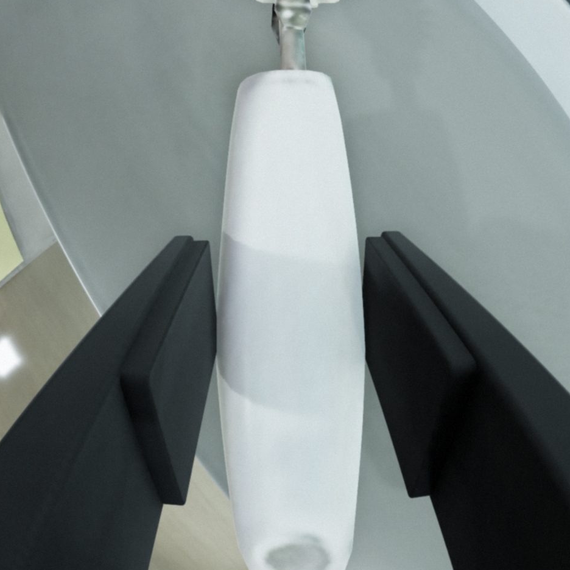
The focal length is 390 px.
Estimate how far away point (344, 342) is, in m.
0.070
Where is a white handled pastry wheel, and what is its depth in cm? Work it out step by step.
Location: (274, 283)
Opposite edges: (219, 259), (359, 259)
Apparent size = 359 - 219 = 140 px
Real size ≈ 2.7 cm
Distance from the camera = focal length * real size / apparent size = 390 * 2.7 / 140 = 7.5 cm
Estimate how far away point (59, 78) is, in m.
0.120
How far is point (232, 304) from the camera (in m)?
0.072
